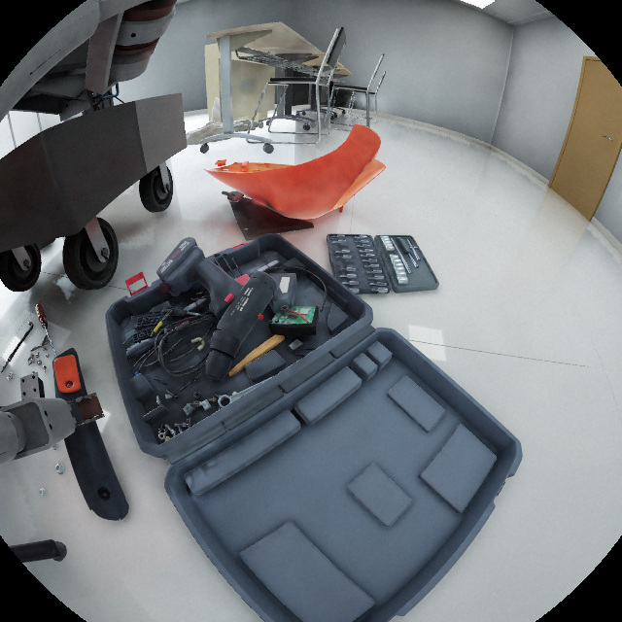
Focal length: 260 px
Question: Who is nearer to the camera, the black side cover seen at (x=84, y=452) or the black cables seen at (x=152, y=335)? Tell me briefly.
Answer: the black side cover

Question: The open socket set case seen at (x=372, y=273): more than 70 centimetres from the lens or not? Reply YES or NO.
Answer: NO

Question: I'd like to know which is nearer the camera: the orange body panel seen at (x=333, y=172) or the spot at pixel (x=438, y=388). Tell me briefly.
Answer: The spot at pixel (x=438, y=388), I think.

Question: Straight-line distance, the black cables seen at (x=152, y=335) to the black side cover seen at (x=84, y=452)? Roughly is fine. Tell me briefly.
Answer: My estimate is 23 centimetres.

